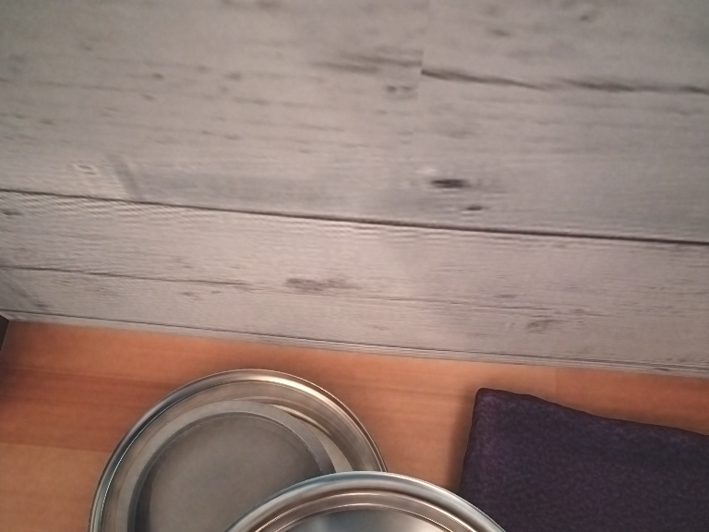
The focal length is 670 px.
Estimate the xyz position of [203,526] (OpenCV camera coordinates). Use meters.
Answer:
(-0.044, 0.077, 0.198)

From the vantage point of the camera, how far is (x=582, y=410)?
0.257 metres

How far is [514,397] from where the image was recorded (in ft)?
0.821

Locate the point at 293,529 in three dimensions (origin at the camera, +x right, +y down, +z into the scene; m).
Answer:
(-0.015, 0.065, 0.165)

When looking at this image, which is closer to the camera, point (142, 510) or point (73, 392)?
point (142, 510)

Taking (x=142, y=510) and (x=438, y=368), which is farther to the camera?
(x=438, y=368)

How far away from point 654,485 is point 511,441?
0.051m

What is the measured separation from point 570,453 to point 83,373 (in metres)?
0.187

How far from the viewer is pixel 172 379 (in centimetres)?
26.3

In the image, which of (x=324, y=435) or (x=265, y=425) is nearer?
(x=265, y=425)

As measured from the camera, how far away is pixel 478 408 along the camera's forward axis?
9.80 inches

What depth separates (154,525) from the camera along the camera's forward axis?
19.8 centimetres

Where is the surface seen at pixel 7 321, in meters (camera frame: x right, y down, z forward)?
(-0.140, 0.023, 0.271)

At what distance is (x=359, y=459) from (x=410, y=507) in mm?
84

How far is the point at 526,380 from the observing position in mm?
261

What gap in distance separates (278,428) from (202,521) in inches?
1.35

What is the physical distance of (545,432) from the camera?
24.5 centimetres

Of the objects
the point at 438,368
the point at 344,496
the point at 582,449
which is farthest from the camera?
the point at 438,368

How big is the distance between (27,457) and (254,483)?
10.5cm

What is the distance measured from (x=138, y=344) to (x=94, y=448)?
0.042 m

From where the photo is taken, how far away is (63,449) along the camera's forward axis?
0.253 metres

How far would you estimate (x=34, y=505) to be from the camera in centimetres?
24.6

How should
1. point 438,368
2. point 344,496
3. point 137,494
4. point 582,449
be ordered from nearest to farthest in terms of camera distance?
point 344,496
point 137,494
point 582,449
point 438,368
